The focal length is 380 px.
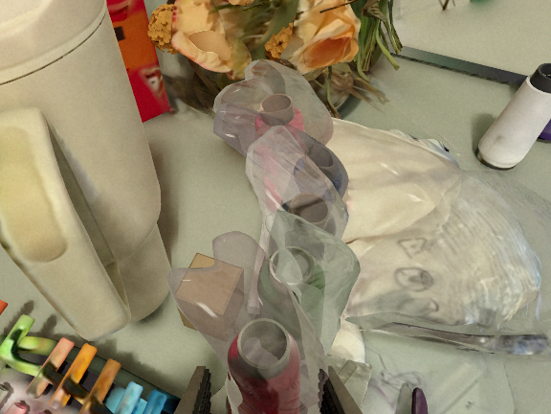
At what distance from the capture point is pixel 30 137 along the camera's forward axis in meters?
0.14

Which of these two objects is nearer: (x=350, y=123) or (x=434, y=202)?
(x=434, y=202)

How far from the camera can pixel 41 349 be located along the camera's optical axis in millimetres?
272

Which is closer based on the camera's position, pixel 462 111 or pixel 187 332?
pixel 187 332

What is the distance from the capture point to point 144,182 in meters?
0.24

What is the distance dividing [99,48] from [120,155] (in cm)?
5.7

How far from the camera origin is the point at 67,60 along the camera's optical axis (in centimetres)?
15.0

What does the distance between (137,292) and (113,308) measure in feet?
0.41

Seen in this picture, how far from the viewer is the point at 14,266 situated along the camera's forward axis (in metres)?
0.36

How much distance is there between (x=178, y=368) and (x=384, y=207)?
0.752ft

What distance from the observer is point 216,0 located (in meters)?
0.36

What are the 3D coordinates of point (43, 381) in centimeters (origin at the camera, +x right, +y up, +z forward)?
(-16.3, -12.3, 25.6)

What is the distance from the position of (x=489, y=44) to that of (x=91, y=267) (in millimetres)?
637

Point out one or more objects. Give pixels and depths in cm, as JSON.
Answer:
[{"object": "pink thread cone", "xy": [277, 97], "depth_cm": 29.8}, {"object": "clear printed plastic bag", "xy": [511, 291], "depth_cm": 34.4}, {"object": "cream tumbler", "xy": [62, 159], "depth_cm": 16.8}]

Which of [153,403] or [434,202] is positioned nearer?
[153,403]

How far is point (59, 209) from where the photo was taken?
0.418ft

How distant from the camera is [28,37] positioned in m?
0.13

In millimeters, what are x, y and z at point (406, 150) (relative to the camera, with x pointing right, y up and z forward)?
(136, 59, 408)
